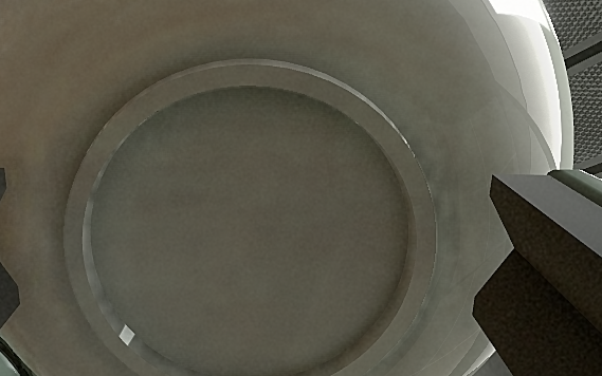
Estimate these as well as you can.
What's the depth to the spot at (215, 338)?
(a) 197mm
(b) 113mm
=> (b)
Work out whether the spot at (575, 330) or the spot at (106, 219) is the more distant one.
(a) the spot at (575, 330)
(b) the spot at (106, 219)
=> (b)
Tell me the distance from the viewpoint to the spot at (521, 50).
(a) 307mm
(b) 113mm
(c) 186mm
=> (b)
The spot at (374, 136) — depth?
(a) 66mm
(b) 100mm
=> (b)
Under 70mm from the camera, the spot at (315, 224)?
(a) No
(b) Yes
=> (a)
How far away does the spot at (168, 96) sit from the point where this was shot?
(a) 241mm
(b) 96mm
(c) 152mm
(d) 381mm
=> (b)
